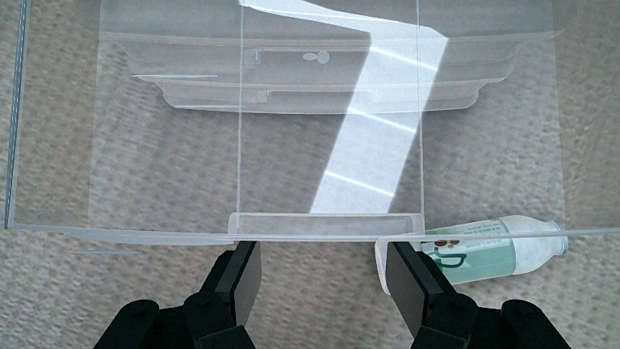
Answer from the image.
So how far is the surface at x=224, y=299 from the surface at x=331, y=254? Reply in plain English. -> About 17.0 cm.
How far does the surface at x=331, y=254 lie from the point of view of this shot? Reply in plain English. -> 32.1 cm, roughly.
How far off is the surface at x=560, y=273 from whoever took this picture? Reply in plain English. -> That's 32.0 cm.
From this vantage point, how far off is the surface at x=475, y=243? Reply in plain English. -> Around 28.6 cm.
